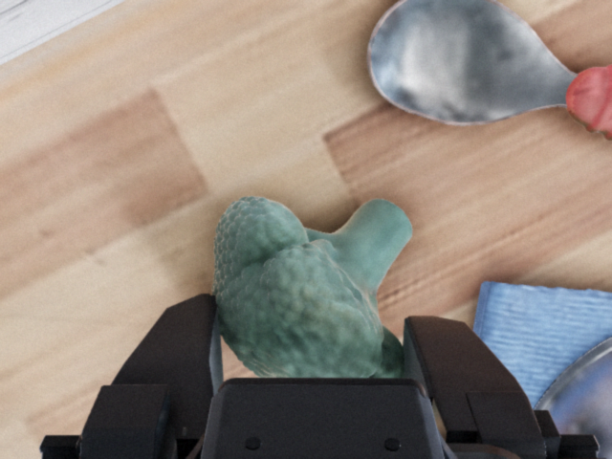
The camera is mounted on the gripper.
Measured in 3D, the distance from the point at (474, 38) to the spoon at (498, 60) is 0.3 inches.
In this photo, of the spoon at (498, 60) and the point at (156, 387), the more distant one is the spoon at (498, 60).
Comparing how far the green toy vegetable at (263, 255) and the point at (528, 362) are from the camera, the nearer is the green toy vegetable at (263, 255).
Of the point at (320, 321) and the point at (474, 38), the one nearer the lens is the point at (320, 321).
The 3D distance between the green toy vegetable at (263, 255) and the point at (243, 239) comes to 0.2 inches.
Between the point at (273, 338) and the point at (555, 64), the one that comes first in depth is the point at (273, 338).
